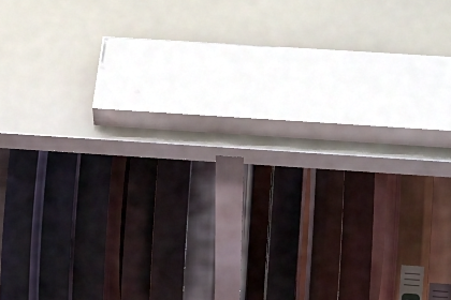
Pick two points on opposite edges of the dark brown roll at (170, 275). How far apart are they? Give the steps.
Actual span ≈ 2.4 cm
Edge pixels: (151, 274), (184, 276)
Span in the image = sqrt((184 - 151)^2 + (276 - 274)^2) = 33 px
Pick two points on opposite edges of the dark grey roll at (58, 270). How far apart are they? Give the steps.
Actual span ≈ 2.4 cm
Edge pixels: (39, 270), (72, 271)
Span in the image = sqrt((72 - 39)^2 + (271 - 270)^2) = 33 px
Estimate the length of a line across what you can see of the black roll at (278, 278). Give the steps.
Actual span ≈ 2.3 cm
Edge pixels: (265, 278), (296, 279)
Span in the image = sqrt((296 - 265)^2 + (279 - 278)^2) = 31 px
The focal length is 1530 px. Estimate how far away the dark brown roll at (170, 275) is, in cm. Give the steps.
Depth = focal length * actual span / span in the image = 1530 * 2.4 / 33 = 111.3 cm
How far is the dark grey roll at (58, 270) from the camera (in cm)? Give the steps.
Depth = focal length * actual span / span in the image = 1530 * 2.4 / 33 = 111.3 cm
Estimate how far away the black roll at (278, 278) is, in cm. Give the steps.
Depth = focal length * actual span / span in the image = 1530 * 2.3 / 31 = 113.5 cm
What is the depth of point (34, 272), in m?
1.104
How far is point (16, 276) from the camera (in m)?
1.080
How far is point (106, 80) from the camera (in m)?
0.964
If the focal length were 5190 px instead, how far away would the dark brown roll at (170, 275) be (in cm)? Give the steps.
Depth = focal length * actual span / span in the image = 5190 * 2.4 / 33 = 377.5 cm
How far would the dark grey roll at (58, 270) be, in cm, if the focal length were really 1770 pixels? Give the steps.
Depth = focal length * actual span / span in the image = 1770 * 2.4 / 33 = 128.7 cm
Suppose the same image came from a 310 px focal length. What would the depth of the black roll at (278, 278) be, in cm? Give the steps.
Depth = focal length * actual span / span in the image = 310 * 2.3 / 31 = 23.0 cm
